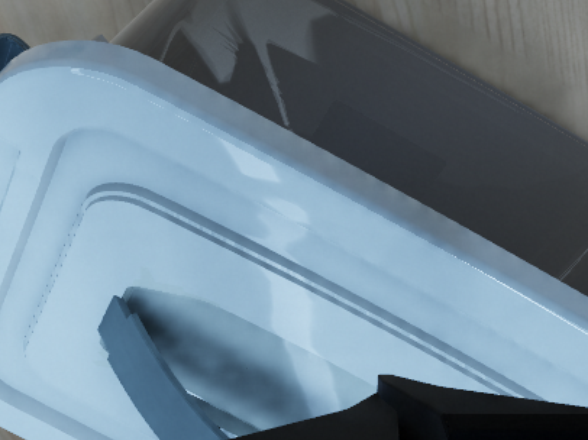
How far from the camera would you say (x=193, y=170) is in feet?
0.895

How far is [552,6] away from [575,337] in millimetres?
141

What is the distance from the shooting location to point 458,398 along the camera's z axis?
11.3cm

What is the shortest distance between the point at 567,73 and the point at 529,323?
13.6 centimetres

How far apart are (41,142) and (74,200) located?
0.94 inches

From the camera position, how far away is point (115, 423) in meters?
0.351

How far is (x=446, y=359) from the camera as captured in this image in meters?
0.288

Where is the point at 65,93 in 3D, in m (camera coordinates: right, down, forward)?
(-0.059, -0.033, 0.260)

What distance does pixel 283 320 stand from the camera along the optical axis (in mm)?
292

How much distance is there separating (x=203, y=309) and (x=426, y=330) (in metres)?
0.069

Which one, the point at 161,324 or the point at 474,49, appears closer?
the point at 161,324

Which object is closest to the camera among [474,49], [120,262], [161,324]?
[120,262]

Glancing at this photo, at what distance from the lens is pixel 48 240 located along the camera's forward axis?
0.303 m

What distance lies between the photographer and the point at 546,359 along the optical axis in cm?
28.3

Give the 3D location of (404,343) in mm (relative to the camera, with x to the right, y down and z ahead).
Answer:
(32, 36, 286)

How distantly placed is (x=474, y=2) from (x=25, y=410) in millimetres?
218

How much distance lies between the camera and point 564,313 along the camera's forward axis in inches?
10.49

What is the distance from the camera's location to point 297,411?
32.5 centimetres

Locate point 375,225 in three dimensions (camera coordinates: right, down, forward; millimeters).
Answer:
(22, 1, 262)

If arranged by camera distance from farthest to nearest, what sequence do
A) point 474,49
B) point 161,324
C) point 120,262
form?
1. point 474,49
2. point 161,324
3. point 120,262
